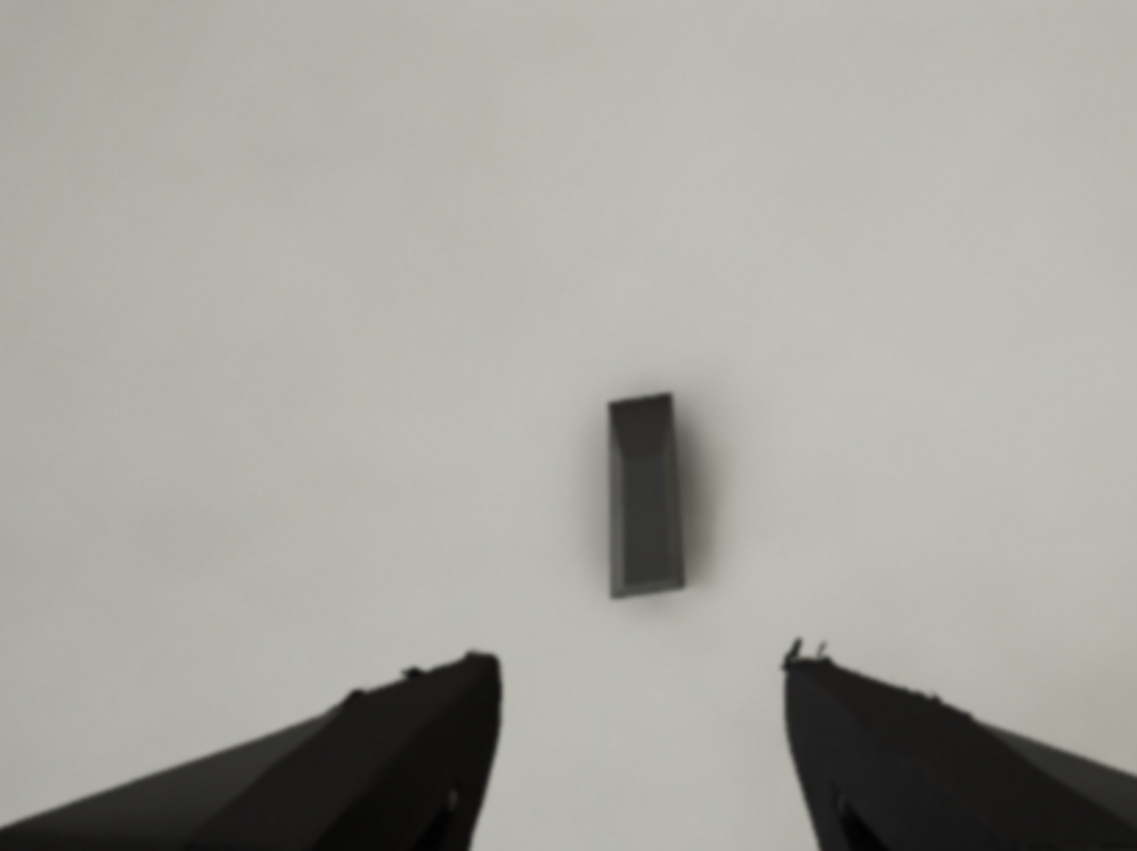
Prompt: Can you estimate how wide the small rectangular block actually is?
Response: About 13 mm

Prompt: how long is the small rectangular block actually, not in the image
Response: About 40 mm

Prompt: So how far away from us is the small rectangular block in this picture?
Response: About 236 mm

